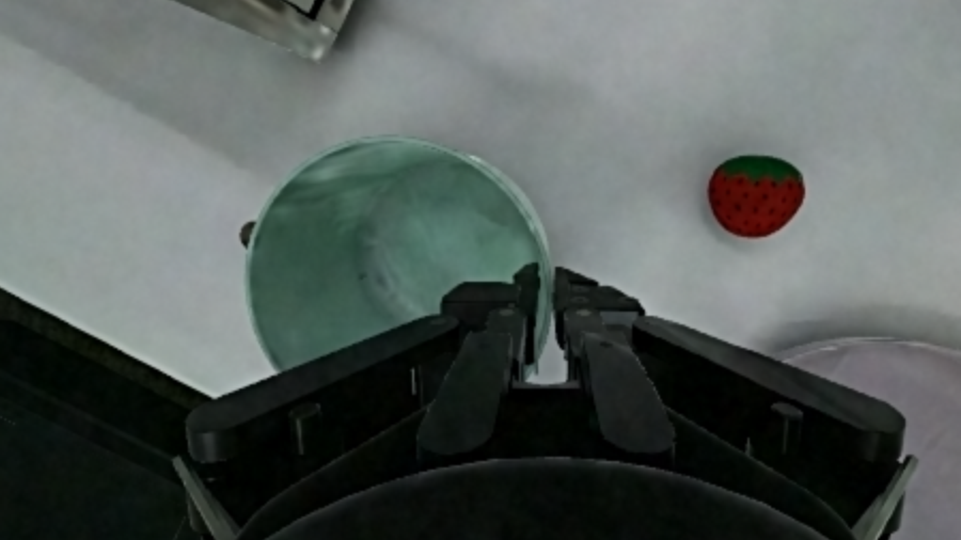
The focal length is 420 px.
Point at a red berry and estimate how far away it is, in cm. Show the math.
Location: (744, 199)
Edge pixels: (755, 155), (755, 239)
Size in the image = 239 − 155 = 84 px
Real size ≈ 4.2 cm
Depth = focal length × real size / size in the image = 420 × 4.2 / 84 = 21.0 cm
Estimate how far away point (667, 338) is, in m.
0.103
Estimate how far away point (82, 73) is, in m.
0.241
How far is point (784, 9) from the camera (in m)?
0.227
